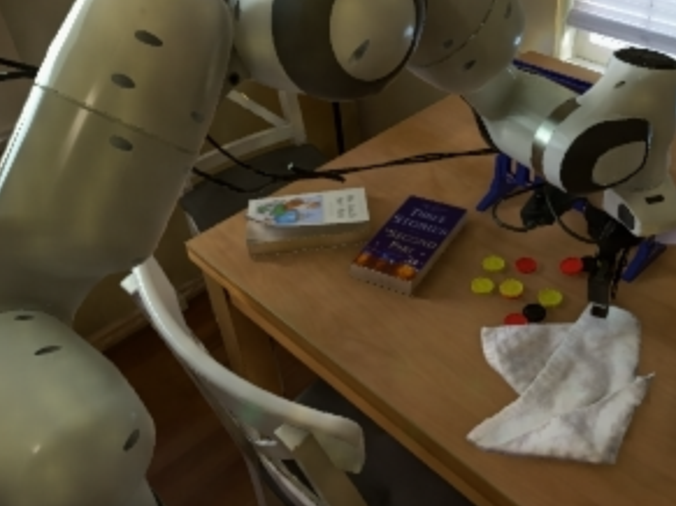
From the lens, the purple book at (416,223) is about 114.8 cm away.
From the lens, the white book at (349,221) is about 114.3 cm away.
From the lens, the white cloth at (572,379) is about 90.8 cm away.
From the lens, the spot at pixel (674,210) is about 80.9 cm away.
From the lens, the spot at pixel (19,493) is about 40.3 cm away.
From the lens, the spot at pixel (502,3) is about 58.7 cm away.
